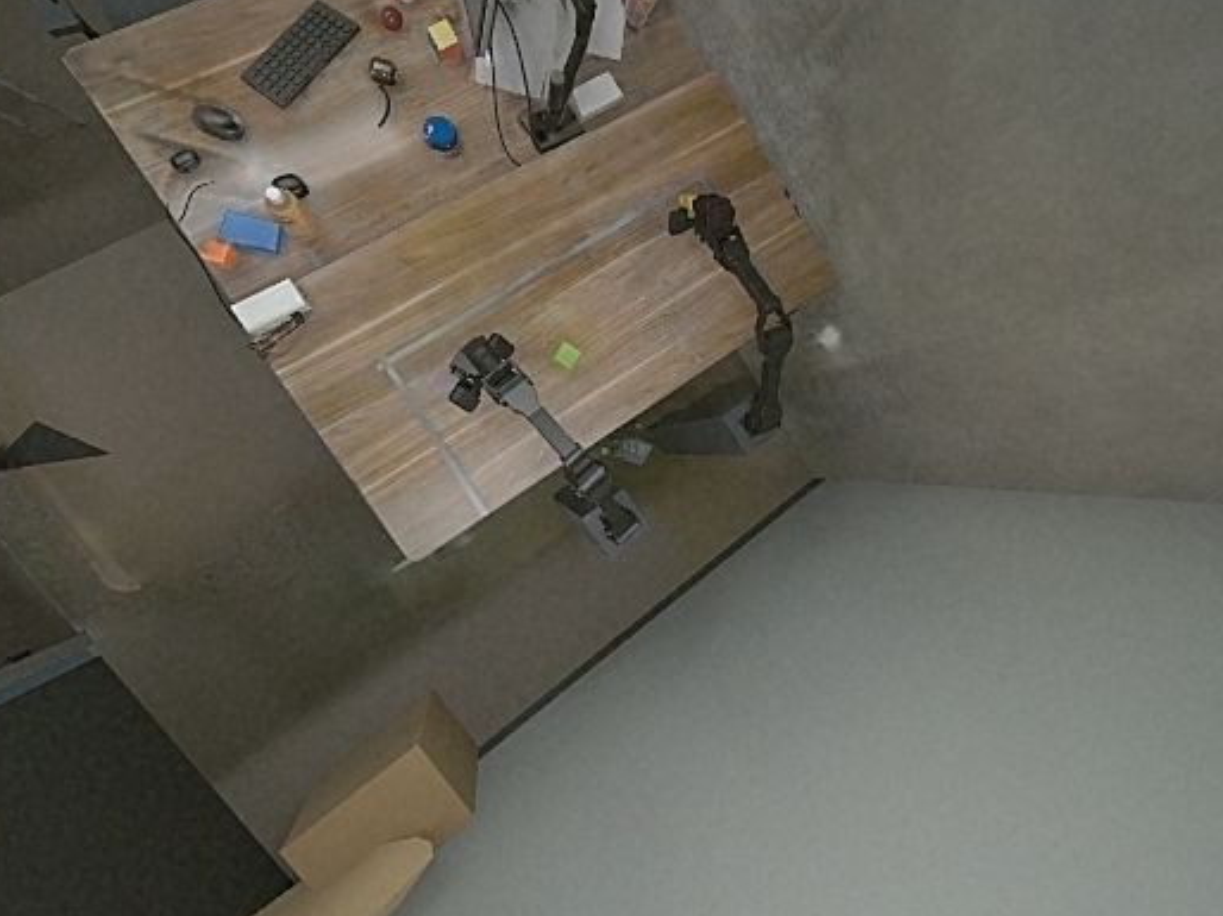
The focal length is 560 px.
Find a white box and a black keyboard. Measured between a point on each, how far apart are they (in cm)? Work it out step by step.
White box: pixel (265, 312), depth ≈ 130.3 cm
Black keyboard: pixel (291, 77), depth ≈ 139.5 cm
Gap across the image ≈ 60.3 cm
Depth gap = 139.5 - 130.3 = 9.2 cm
Straight-line distance = √(gap across the image² + depth gap²) = √(60.3² + 9.2²) = 61.0 cm
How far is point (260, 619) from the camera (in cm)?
206.3
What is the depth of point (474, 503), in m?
1.454
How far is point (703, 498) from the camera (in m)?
2.545
